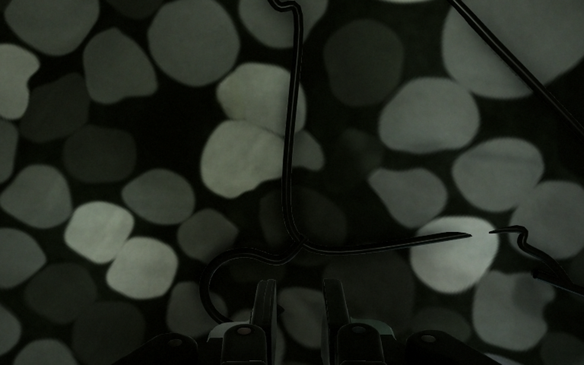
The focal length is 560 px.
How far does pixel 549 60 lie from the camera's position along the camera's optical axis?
317 millimetres

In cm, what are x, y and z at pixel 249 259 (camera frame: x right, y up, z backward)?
(-2.6, -4.8, -35.0)

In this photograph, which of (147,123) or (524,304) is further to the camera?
(524,304)

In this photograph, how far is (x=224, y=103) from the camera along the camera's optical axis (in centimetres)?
32.6

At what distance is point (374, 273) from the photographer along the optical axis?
34.3 centimetres

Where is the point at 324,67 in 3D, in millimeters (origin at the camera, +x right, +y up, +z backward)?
(18, 65, -316)

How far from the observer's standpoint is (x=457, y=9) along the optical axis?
0.304 metres

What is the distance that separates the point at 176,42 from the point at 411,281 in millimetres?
197

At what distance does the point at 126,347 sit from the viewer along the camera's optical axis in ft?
1.103

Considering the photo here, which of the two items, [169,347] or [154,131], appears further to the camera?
[154,131]

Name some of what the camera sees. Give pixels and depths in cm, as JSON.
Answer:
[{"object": "black hanger", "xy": [298, 39], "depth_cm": 30.6}]

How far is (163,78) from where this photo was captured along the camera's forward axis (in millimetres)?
331

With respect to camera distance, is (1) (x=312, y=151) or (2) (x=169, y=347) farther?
(1) (x=312, y=151)

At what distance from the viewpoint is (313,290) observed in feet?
1.160

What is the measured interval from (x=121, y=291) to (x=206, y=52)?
0.499ft

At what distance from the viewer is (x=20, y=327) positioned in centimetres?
34.2

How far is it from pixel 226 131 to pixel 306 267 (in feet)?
0.319

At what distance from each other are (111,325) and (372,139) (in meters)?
0.192
